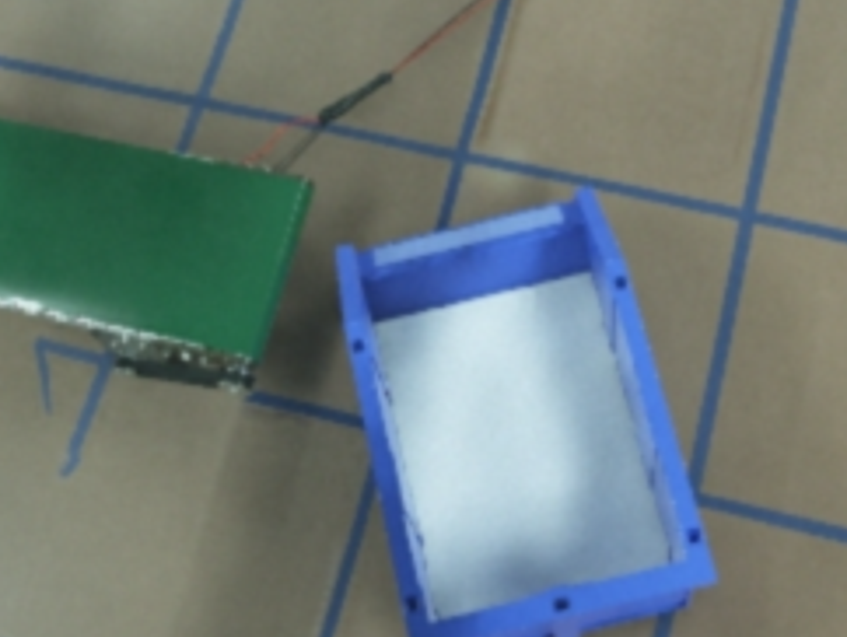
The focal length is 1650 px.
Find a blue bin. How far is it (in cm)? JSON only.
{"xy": [383, 292], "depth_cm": 129.1}
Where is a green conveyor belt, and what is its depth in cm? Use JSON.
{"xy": [78, 215], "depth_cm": 132.7}
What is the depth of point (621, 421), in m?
1.253
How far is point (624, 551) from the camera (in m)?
1.213
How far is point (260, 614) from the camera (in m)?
1.244
